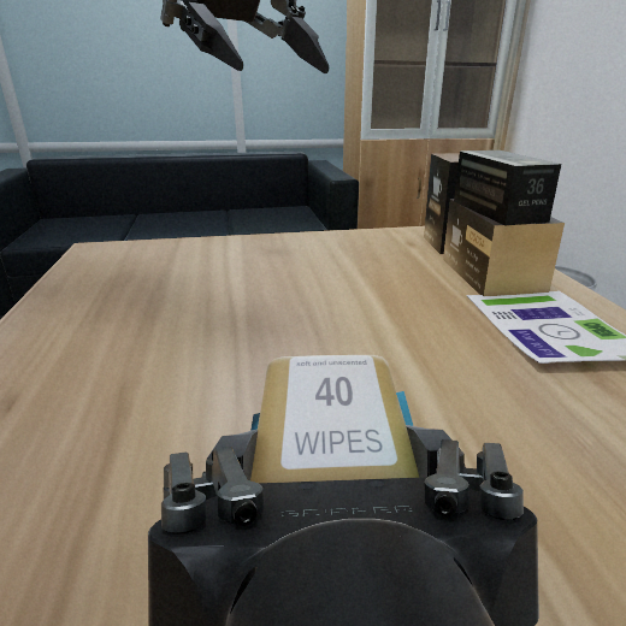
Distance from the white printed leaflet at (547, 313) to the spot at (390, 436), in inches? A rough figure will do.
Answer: approximately 17 in
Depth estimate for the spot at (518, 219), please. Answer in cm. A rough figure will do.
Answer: approximately 56 cm
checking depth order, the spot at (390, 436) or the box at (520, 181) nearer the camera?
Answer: the spot at (390, 436)
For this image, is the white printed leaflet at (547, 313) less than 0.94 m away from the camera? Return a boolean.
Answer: true
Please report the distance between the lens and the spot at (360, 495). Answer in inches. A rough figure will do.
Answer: approximately 5 in
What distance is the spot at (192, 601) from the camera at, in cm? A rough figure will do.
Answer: approximately 10 cm
